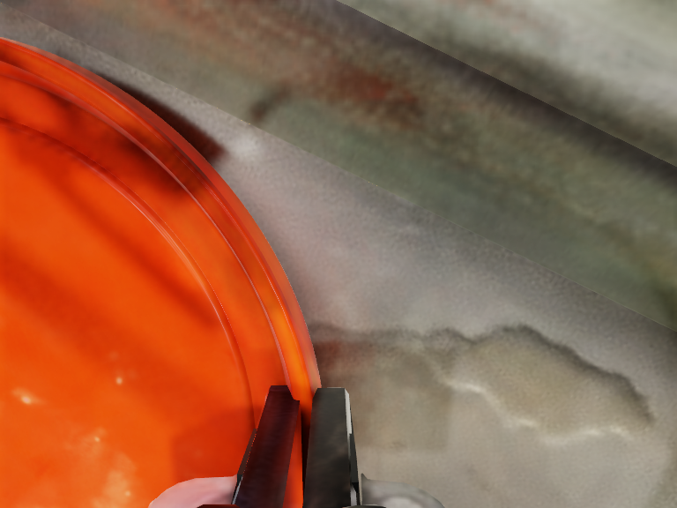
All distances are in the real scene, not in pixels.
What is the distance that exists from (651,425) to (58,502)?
0.443ft

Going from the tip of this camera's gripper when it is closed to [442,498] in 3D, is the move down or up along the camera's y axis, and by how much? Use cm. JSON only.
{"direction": "down", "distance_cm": 2.4}

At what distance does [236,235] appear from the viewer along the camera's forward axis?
0.285 feet

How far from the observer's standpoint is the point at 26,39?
0.10 meters

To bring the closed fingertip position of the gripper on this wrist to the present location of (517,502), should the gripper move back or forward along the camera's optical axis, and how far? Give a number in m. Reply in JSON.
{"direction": "forward", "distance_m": 0.018}

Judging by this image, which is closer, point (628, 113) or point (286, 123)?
point (628, 113)

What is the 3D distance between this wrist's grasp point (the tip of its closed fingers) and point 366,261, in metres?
0.04

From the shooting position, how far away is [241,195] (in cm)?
10.9

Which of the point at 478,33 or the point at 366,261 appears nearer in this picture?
the point at 478,33

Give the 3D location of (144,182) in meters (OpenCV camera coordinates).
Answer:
(-0.037, -0.014, 0.095)

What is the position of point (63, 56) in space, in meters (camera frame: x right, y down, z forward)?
(-0.058, -0.042, 0.105)

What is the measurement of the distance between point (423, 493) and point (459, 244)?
5.2 centimetres

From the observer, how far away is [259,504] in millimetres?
65

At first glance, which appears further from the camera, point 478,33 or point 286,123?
point 286,123

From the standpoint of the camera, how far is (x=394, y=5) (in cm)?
8.4

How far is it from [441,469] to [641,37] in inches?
3.86

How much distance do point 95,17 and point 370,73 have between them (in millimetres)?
58

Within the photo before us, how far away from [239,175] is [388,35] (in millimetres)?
42

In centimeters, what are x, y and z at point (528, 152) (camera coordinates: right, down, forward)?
(3.6, -1.9, 9.6)

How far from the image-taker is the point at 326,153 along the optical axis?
10.4cm

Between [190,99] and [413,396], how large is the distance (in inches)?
3.24

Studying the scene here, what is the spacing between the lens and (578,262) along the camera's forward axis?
104 millimetres

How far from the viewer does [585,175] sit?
9.5cm

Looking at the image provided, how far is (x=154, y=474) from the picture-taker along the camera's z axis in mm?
109

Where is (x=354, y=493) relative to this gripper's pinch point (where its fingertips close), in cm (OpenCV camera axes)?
(0.8, -0.2, -3.3)
